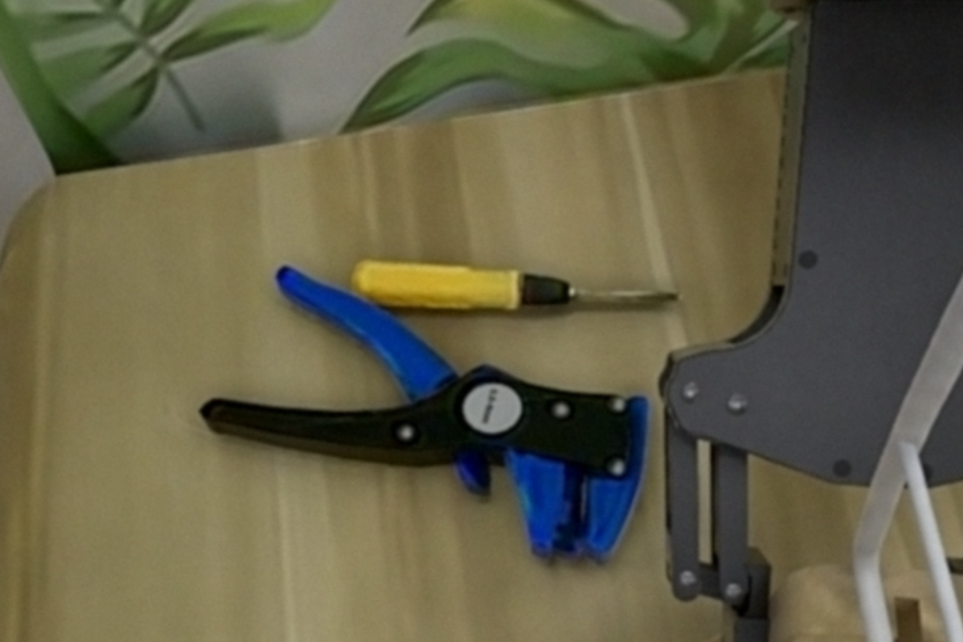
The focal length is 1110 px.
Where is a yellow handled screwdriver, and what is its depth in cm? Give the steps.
Position in the image: (385, 275)
Endpoints: (352, 281), (664, 300)
Apparent size = √((664 - 352)² + (300 - 281)²) = 313 px
True size ≈ 12.8 cm
Distance from the camera = focal length × true size / apparent size = 1110 × 12.8 / 313 = 45.4 cm
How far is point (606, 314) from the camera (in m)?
0.461
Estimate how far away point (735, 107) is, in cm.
49.9
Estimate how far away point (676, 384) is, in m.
0.232
